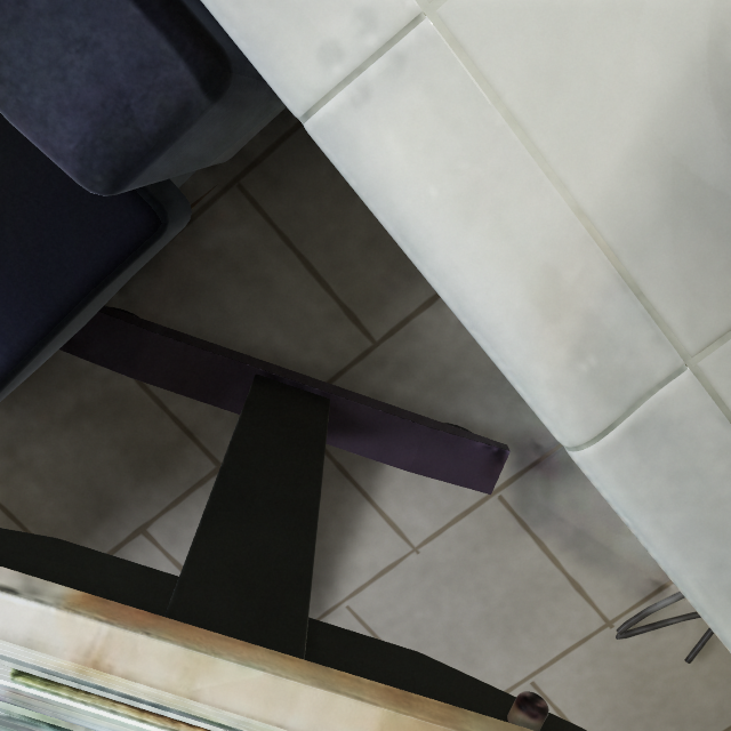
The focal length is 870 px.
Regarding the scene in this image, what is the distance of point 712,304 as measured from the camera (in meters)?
0.31

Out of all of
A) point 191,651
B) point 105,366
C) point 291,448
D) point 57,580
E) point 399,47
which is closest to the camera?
point 399,47

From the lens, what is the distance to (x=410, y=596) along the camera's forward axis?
4.615ft

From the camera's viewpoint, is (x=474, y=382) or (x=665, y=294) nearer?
(x=665, y=294)

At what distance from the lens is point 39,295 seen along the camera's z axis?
0.82 m

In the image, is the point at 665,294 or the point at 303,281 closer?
the point at 665,294

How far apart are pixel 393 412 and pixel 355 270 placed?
216 millimetres

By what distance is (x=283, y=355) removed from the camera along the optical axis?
128.7 cm

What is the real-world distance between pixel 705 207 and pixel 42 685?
19.07 inches

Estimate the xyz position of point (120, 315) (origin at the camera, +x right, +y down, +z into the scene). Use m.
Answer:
(-0.325, -0.066, 1.160)

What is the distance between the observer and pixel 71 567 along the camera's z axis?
646 mm

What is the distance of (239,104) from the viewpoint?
72.1 centimetres

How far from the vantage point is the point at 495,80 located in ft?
0.95

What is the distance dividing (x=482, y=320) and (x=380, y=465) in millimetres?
1045

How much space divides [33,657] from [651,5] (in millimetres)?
526

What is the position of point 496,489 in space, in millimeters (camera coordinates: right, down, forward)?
(203, 192, 1352)

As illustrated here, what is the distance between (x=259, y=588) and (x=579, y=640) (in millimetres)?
894

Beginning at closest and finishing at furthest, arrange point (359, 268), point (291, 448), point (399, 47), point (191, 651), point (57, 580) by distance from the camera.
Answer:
point (399, 47) → point (191, 651) → point (57, 580) → point (291, 448) → point (359, 268)

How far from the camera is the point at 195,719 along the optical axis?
0.58 metres

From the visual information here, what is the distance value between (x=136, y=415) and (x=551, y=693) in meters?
0.82

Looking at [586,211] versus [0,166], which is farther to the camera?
[0,166]

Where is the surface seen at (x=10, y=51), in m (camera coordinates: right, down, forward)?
(-0.243, -0.215, 0.599)

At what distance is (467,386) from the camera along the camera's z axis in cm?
130.2
